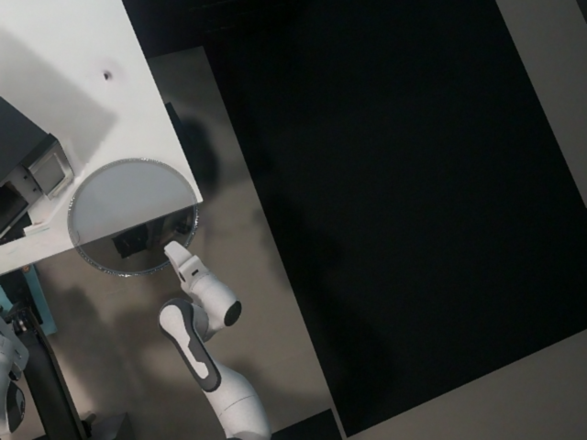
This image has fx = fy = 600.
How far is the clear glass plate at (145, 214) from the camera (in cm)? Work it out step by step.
Physical span ~ 37.7 cm
Edge pixels: (87, 262), (178, 171)
Span in the image = sqrt((178 - 87)**2 + (262 - 171)**2) = 129 px
Distance from the camera = focal length * physical span / span in the image = 600 * 37.7 / 129 = 175.3 cm
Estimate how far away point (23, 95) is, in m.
1.811
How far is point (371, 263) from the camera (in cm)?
274.3
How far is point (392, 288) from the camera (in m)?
2.740
